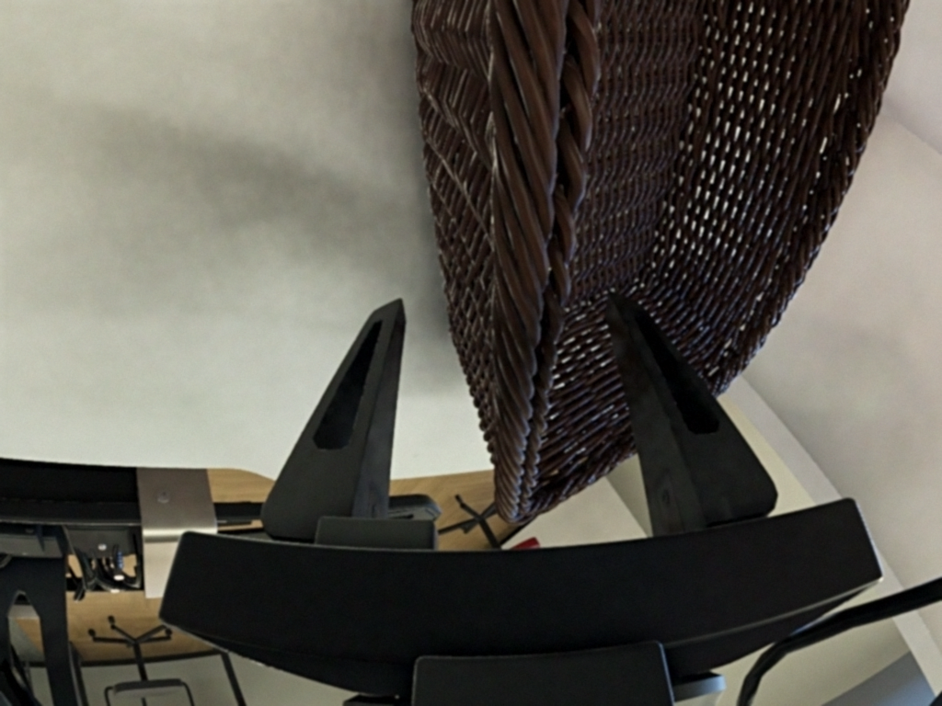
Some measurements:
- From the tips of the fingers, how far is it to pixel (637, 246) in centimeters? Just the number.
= 16.8
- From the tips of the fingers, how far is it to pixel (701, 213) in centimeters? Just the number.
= 16.8
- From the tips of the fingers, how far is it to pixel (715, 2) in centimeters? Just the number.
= 18.4
